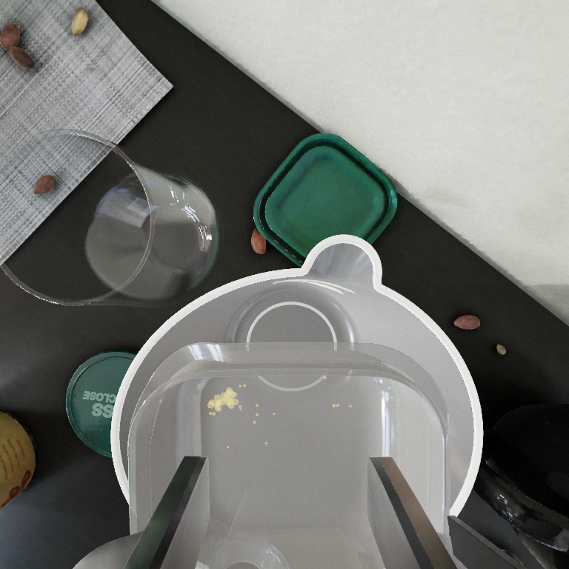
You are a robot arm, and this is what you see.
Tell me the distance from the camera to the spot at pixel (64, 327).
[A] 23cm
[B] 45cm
[A] 23cm
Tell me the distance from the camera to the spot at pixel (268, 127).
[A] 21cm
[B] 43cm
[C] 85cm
[A] 21cm
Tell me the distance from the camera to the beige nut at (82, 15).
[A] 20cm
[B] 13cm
[A] 20cm
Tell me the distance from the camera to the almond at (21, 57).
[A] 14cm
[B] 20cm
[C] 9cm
[B] 20cm
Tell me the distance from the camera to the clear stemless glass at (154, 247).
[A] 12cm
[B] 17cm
[A] 12cm
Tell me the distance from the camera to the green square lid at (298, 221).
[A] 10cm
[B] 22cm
[B] 22cm
